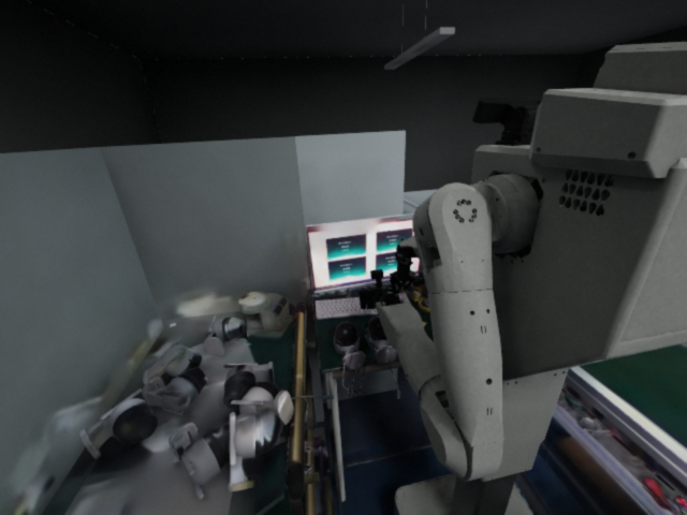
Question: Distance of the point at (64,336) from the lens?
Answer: about 814 millimetres

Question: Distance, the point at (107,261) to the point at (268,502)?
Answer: about 934 millimetres

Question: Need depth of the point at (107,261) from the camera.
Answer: about 1027 millimetres

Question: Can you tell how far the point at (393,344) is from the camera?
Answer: about 808 millimetres

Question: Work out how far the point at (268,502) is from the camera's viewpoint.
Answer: about 645 millimetres

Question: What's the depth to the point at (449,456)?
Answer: about 516 millimetres

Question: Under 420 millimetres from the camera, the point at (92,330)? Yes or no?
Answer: no

